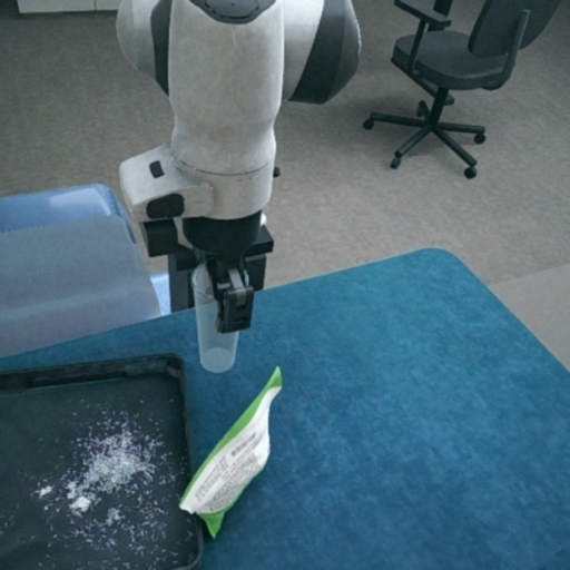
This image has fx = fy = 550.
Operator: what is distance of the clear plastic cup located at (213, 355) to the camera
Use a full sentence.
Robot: The z-distance from the camera to the clear plastic cup located at (213, 355) is 25.2 inches.
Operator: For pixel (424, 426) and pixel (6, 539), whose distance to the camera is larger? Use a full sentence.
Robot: For pixel (424, 426) versus pixel (6, 539), the deeper object is pixel (424, 426).
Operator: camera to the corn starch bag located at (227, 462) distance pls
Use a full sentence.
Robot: The range from the camera to the corn starch bag located at (227, 462) is 21.1 inches.
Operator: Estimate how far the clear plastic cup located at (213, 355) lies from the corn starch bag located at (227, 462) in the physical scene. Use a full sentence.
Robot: The corn starch bag located at (227, 462) and the clear plastic cup located at (213, 355) are 5.5 inches apart.
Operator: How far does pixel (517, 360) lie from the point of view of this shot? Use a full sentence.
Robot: Pixel (517, 360) appears at a camera distance of 33.2 inches.
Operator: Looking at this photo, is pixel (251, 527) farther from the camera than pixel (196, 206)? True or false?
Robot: true
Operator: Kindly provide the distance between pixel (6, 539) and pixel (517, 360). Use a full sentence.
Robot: Pixel (6, 539) and pixel (517, 360) sit about 28.2 inches from each other.
